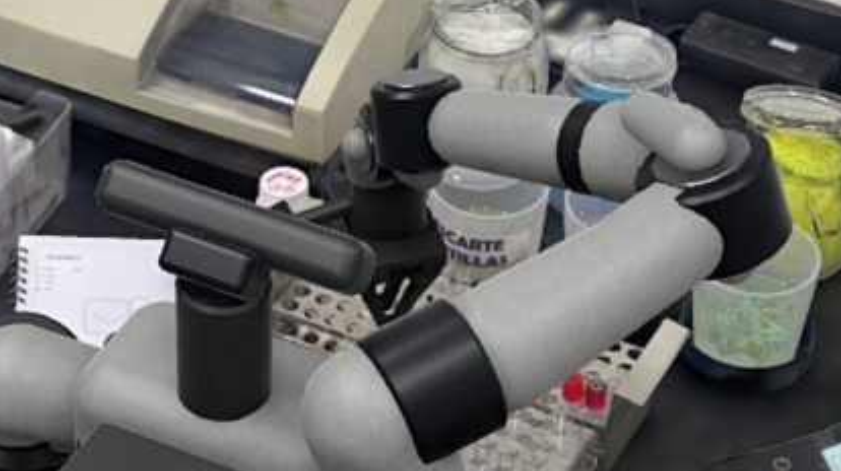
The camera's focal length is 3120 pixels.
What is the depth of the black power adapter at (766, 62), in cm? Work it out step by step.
Physical size: about 14.0 cm
Edge pixels: (682, 34), (832, 84)
Size in pixels = sqrt((832 - 682)^2 + (84 - 34)^2) = 158 px
Distance from the camera = focal length * physical size / size in pixels = 3120 * 14.0 / 158 = 276.5 cm
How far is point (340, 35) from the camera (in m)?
2.533
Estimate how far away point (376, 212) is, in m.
2.271
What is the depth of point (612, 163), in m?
2.010
